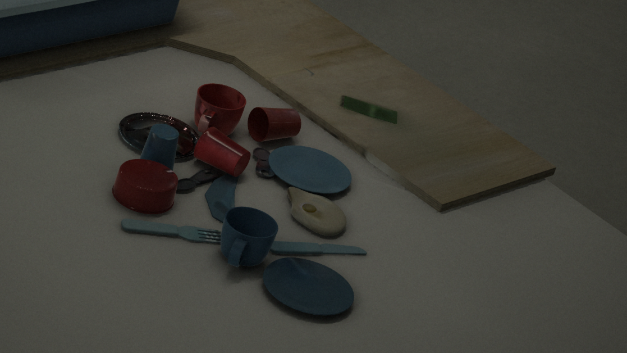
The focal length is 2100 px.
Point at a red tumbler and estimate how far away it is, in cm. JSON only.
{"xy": [259, 121], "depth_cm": 248.6}
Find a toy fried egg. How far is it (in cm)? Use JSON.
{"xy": [304, 210], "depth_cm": 233.7}
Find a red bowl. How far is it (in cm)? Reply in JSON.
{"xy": [151, 197], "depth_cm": 226.2}
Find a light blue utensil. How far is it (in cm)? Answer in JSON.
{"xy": [282, 245], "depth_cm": 227.5}
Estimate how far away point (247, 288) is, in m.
2.196
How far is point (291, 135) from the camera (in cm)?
248.2
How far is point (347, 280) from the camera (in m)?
2.256
